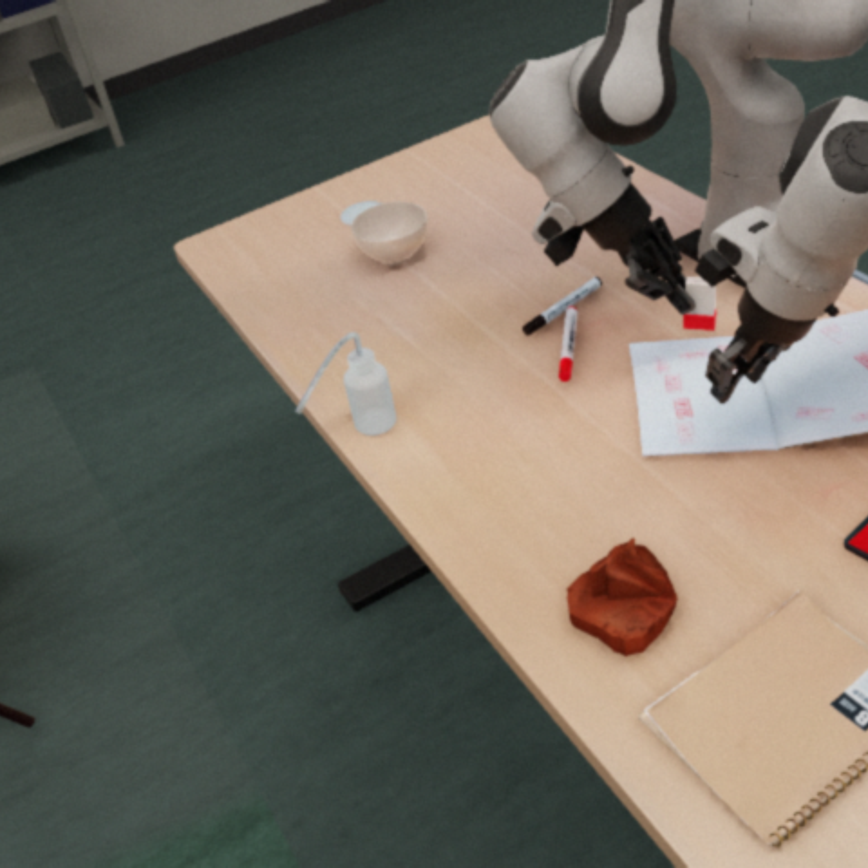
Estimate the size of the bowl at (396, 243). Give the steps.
Actual size ≈ 11.0 cm
Edge pixels: (356, 242), (428, 224)
Size in the image = √((428 - 356)² + (242 - 224)²) = 74 px
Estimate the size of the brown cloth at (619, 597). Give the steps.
Actual size ≈ 9.0 cm
Edge pixels: (590, 568), (658, 635)
Size in the image = √((658 - 590)² + (635 - 568)²) = 95 px
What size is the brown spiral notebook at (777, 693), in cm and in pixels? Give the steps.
Actual size ≈ 15.4 cm
Edge pixels: (735, 645), (853, 780)
Size in the image = √((853 - 735)² + (780 - 645)²) = 179 px
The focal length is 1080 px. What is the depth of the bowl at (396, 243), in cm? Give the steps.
Depth = focal length × actual size / size in the image = 1080 × 11.0 / 74 = 160.5 cm
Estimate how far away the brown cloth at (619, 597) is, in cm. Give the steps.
Depth = focal length × actual size / size in the image = 1080 × 9.0 / 95 = 102.3 cm
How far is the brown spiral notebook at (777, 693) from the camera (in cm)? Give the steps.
Depth = focal length × actual size / size in the image = 1080 × 15.4 / 179 = 92.9 cm
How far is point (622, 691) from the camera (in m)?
1.001
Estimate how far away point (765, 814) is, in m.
0.881
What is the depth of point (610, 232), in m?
1.243
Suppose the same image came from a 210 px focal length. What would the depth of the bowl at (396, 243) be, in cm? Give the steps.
Depth = focal length × actual size / size in the image = 210 × 11.0 / 74 = 31.2 cm
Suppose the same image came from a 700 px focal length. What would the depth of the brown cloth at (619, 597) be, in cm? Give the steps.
Depth = focal length × actual size / size in the image = 700 × 9.0 / 95 = 66.3 cm
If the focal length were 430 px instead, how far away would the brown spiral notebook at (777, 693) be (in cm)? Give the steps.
Depth = focal length × actual size / size in the image = 430 × 15.4 / 179 = 37.0 cm
